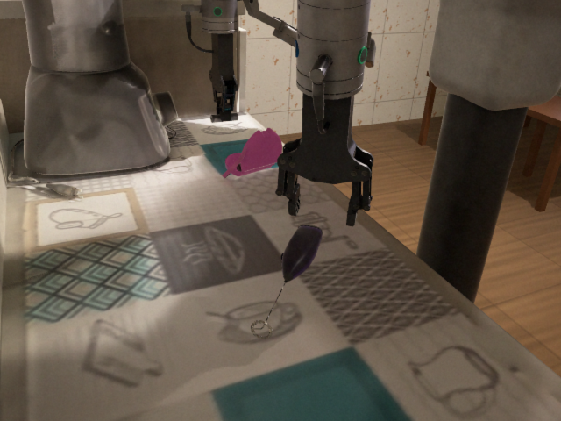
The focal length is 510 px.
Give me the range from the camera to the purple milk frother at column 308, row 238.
59.9cm
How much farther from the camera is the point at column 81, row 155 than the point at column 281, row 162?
26.8cm
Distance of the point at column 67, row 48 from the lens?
71.1cm
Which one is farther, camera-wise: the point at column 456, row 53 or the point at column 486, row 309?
The point at column 486, row 309
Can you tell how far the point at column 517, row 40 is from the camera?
70.2cm
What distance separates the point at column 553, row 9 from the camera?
68.8cm
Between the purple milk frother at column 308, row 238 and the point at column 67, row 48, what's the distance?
42.9cm
